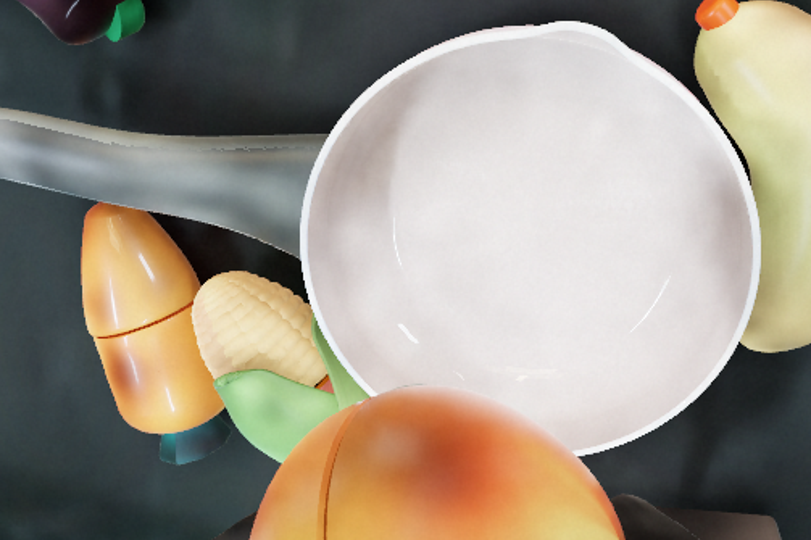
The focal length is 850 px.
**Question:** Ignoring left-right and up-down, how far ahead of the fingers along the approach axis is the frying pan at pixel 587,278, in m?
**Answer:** 0.111

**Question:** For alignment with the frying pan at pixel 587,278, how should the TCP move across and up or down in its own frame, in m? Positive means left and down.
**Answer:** (-0.034, 0.011)

